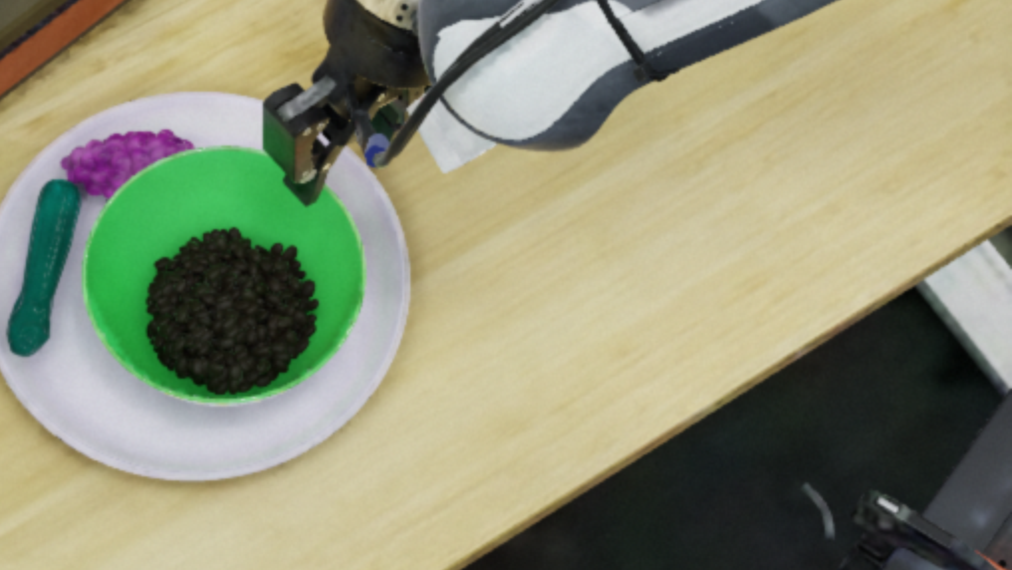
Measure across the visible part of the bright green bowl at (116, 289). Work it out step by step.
Physical size ≈ 15.6 cm
Opposite edges: (99, 211), (344, 341)
Size in the image = √((344 − 99)² + (341 − 211)²) = 277 px
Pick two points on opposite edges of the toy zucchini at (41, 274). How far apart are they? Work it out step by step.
Physical size ≈ 11.0 cm
Opposite edges: (21, 356), (65, 179)
Size in the image = √((65 − 21)² + (356 − 179)²) = 182 px
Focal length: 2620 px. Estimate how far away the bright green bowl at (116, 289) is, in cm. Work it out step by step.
Distance from the camera = focal length × physical size ÷ size in the image = 2620 × 15.6 ÷ 277 = 147.6 cm
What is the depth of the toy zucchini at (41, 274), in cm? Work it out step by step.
Distance from the camera = focal length × physical size ÷ size in the image = 2620 × 11.0 ÷ 182 = 158.4 cm
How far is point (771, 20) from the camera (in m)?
1.078
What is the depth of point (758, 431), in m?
2.387
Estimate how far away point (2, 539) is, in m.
1.454
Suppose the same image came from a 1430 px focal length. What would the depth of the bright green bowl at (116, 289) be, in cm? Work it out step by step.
Distance from the camera = focal length × physical size ÷ size in the image = 1430 × 15.6 ÷ 277 = 80.5 cm
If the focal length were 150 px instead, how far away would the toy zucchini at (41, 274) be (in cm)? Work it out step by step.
Distance from the camera = focal length × physical size ÷ size in the image = 150 × 11.0 ÷ 182 = 9.1 cm
